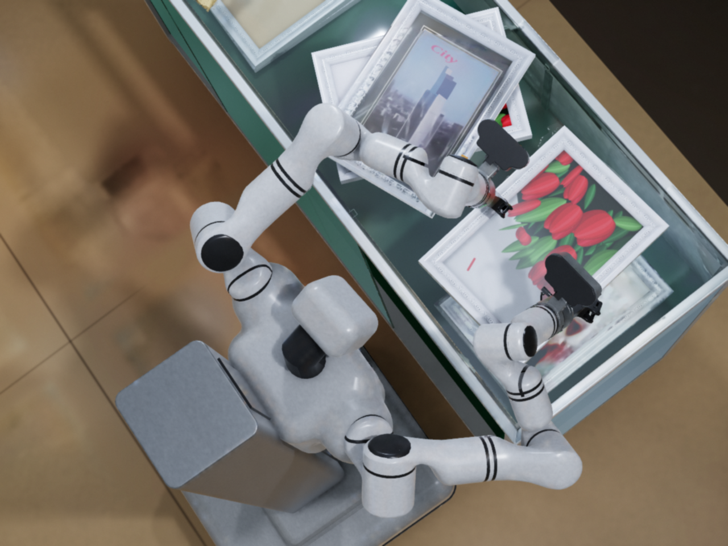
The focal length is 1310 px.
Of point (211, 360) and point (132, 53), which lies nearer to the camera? Point (211, 360)
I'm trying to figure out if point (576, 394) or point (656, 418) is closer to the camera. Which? Point (576, 394)
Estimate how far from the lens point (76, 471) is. 11.1 feet
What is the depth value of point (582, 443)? 10.8 feet
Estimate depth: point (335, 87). 7.9 feet
